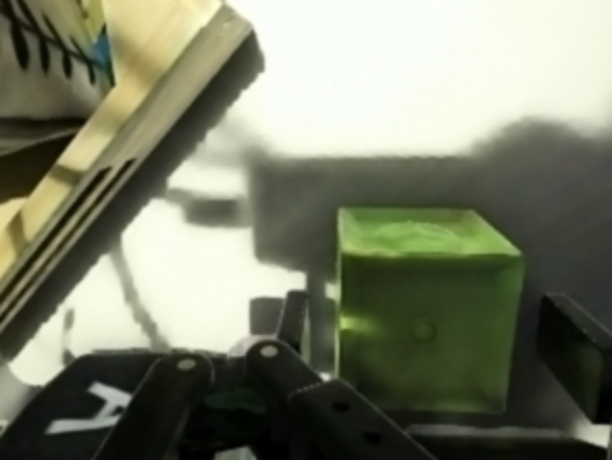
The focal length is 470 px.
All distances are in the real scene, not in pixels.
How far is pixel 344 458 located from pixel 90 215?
14.5cm

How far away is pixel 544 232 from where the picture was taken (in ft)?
0.621

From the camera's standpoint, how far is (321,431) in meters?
0.082

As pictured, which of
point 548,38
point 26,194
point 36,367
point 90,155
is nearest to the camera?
point 90,155

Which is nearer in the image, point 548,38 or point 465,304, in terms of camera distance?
point 465,304

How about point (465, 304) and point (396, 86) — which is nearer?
point (465, 304)

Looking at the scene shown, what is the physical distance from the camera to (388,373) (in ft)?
0.503

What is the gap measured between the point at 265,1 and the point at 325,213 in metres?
0.083

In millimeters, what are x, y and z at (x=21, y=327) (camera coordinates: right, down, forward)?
(-129, 44, 214)

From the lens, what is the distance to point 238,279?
202 mm

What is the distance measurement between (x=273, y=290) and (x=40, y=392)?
0.099 metres

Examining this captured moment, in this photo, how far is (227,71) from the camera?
0.580 feet

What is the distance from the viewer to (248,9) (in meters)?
0.170

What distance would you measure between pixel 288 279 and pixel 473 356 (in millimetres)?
81

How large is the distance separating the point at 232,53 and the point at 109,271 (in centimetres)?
10.7

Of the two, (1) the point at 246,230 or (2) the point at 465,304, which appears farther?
(1) the point at 246,230

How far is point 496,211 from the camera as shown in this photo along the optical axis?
0.188m

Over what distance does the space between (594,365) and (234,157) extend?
0.449 ft

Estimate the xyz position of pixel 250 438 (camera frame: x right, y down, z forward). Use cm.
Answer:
(-1.3, 4.9, 11.2)

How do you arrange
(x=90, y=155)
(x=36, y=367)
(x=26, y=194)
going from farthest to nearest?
1. (x=36, y=367)
2. (x=26, y=194)
3. (x=90, y=155)

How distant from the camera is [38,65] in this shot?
132 millimetres

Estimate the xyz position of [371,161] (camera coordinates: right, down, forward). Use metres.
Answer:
(0.026, -0.027, 0.184)

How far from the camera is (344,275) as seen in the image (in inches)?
5.52
